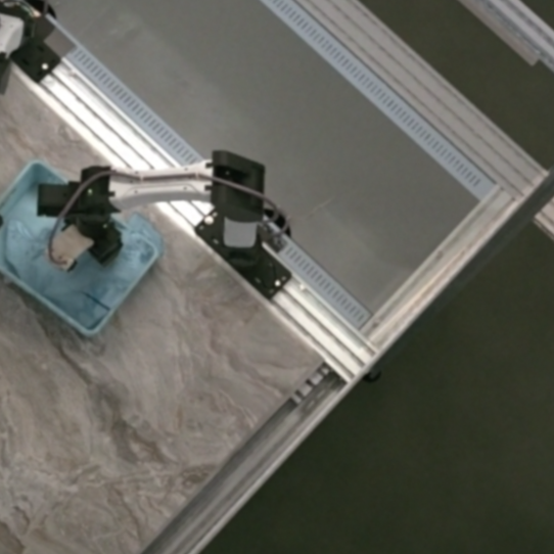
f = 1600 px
The estimated depth of the spot at (x=349, y=436) from the camera is 3.8 m.
Measured from the camera, the spot at (x=546, y=118) is 4.1 m away.
The estimated depth of the spot at (x=493, y=287) from the camera is 3.9 m.
